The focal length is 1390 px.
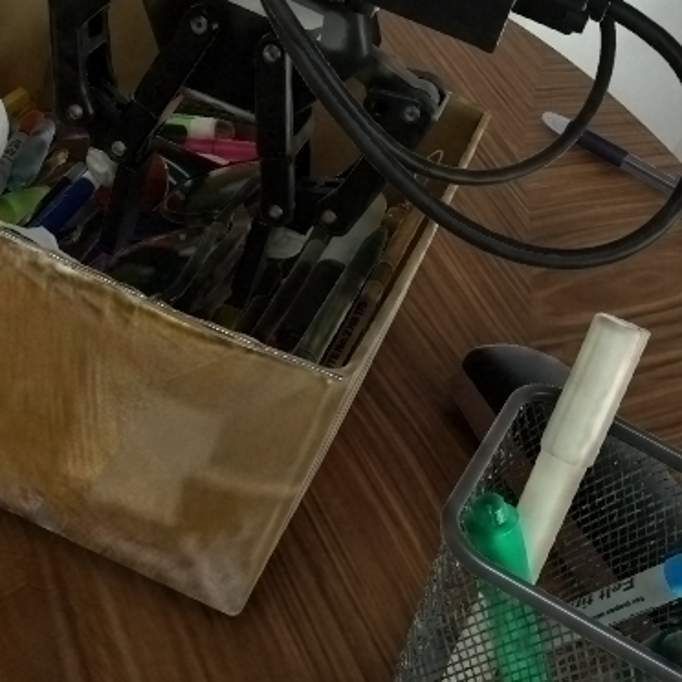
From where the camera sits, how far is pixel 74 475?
45.9 centimetres

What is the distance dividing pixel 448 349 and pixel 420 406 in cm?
5.0

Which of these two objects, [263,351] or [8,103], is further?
[8,103]

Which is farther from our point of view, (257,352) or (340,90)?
(257,352)

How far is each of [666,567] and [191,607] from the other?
0.16 metres

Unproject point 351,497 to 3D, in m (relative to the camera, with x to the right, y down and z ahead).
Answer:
(0.004, 0.061, 0.544)

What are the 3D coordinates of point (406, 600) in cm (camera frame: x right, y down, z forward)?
(2.4, 9.5, 51.0)

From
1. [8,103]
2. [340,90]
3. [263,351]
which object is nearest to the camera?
[340,90]

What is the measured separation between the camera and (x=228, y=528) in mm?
453

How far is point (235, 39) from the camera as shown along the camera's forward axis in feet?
1.50

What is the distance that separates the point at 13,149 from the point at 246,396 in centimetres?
19.0

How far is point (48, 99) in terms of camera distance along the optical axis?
0.65m

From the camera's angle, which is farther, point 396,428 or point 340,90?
point 396,428

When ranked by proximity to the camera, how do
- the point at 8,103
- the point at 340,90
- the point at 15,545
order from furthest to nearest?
the point at 8,103 > the point at 15,545 > the point at 340,90

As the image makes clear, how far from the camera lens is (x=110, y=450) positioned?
1.471 feet

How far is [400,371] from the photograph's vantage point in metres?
0.62

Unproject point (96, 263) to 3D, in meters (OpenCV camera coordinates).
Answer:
(-0.093, -0.030, 0.524)

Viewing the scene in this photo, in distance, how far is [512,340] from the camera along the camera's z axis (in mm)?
672

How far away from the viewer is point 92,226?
1.773 ft

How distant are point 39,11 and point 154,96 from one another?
169 millimetres

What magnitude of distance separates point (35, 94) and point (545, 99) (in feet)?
1.25

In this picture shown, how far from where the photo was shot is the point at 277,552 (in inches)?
19.97

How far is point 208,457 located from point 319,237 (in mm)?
167
